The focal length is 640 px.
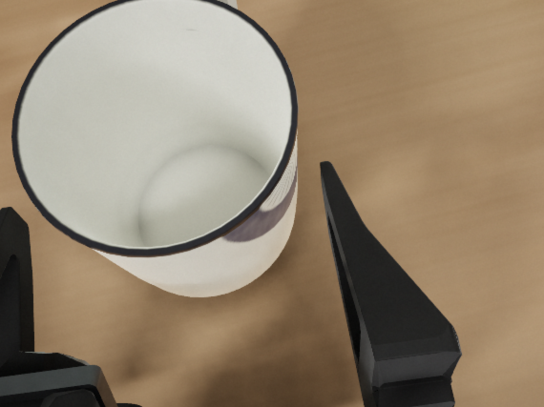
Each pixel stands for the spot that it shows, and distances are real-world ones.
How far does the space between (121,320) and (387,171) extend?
12.5 cm

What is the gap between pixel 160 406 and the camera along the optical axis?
0.245 m

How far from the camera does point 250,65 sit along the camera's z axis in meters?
0.205

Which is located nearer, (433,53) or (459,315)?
(459,315)

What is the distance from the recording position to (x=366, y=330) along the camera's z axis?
5.89 inches

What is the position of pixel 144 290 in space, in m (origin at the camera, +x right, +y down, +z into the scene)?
(-0.052, 0.035, 0.261)

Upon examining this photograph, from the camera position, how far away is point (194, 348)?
0.251 metres

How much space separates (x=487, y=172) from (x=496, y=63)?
0.052m

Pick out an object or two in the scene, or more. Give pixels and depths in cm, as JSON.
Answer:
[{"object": "white mug", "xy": [211, 189], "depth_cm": 26.5}]

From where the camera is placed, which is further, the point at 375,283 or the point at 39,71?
the point at 39,71

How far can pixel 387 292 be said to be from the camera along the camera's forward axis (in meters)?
0.156

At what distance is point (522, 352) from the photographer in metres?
0.240

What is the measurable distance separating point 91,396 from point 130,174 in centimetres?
18.5

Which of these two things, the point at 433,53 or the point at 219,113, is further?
the point at 433,53

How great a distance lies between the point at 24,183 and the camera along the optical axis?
0.172 m

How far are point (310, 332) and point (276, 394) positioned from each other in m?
0.027

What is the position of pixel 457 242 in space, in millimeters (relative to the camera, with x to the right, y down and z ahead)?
(74, 16, 256)

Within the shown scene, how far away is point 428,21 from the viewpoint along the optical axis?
29.1 centimetres
